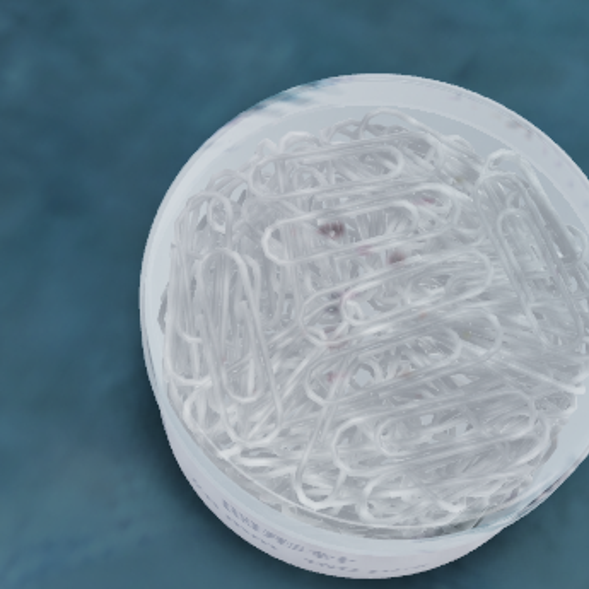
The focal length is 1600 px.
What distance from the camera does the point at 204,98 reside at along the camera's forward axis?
24.7 cm

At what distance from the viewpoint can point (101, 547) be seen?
22.2 cm

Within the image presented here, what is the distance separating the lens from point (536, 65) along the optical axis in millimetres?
252

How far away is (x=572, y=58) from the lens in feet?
0.831

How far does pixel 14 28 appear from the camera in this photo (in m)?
0.249

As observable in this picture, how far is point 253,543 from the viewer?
0.220m

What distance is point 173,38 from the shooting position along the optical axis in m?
0.250

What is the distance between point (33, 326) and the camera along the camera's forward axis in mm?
232

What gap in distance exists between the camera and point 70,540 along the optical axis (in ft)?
0.729
